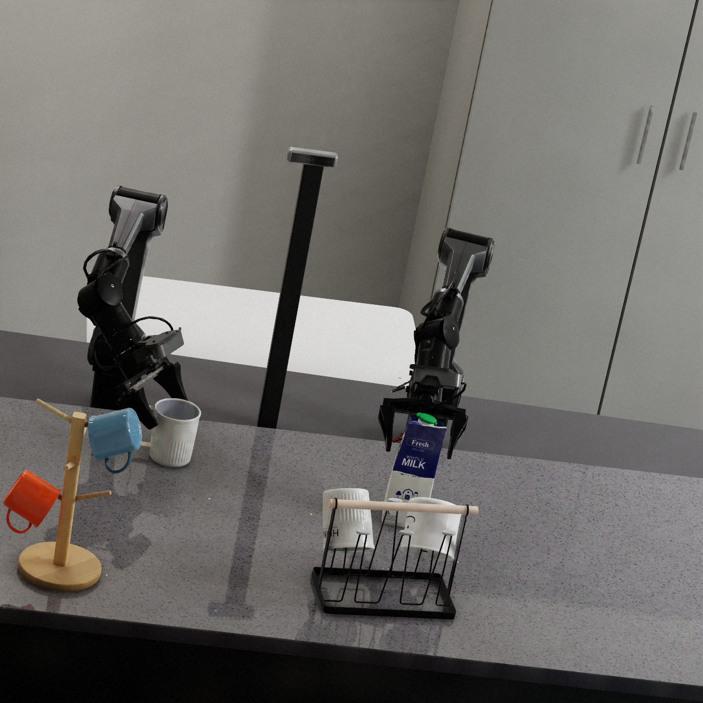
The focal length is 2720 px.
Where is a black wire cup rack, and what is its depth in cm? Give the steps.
Pixel: (448, 509)
Edges: (391, 616), (397, 498)
Size in the image = √((397 − 391)² + (616 − 498)²) = 118 px
Actual size ≈ 19.3 cm
Depth = focal length × actual size / size in the image = 2720 × 19.3 / 118 = 444.9 cm
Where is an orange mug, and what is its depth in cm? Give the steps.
Pixel: (24, 492)
Edges: (11, 529), (42, 479)
Size in the image = √((42 − 11)² + (529 − 479)²) = 59 px
Actual size ≈ 9.4 cm
Depth = focal length × actual size / size in the image = 2720 × 9.4 / 59 = 433.4 cm
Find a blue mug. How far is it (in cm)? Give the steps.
Pixel: (104, 430)
Edges: (110, 412), (123, 471)
Size in the image = √((123 − 110)² + (471 − 412)²) = 60 px
Actual size ≈ 9.4 cm
Depth = focal length × actual size / size in the image = 2720 × 9.4 / 60 = 426.1 cm
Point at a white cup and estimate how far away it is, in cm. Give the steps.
Pixel: (173, 445)
Edges: (162, 465), (177, 398)
Size in the image = √((177 − 162)² + (465 − 398)²) = 69 px
Actual size ≈ 12.2 cm
Depth = focal length × actual size / size in the image = 2720 × 12.2 / 69 = 480.9 cm
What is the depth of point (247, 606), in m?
4.383
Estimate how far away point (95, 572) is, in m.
4.369
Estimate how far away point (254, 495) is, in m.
4.715
